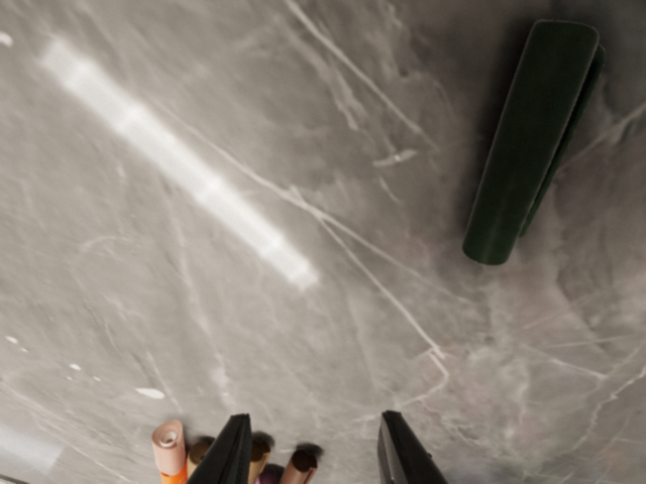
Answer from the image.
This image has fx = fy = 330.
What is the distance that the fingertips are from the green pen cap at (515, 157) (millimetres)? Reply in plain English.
Estimated at 85 millimeters.
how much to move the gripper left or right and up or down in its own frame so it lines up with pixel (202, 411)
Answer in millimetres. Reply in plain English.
In the gripper's own frame, pointing the fingers straight at pixel (202, 411) calls for a shift of 61 millimeters to the left and 72 millimeters down.
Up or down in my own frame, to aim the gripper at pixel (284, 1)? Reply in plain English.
Shift up.
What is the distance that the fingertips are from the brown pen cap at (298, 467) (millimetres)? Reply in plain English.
Estimated at 124 millimeters.
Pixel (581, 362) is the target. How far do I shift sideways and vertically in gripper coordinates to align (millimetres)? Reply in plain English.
It's 112 millimeters to the right and 21 millimeters down in the gripper's frame.
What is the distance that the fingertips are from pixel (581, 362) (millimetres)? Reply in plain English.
Estimated at 123 millimeters.
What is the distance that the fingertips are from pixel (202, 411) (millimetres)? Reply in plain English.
Estimated at 114 millimeters.
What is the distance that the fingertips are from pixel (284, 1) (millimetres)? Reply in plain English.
Estimated at 104 millimeters.
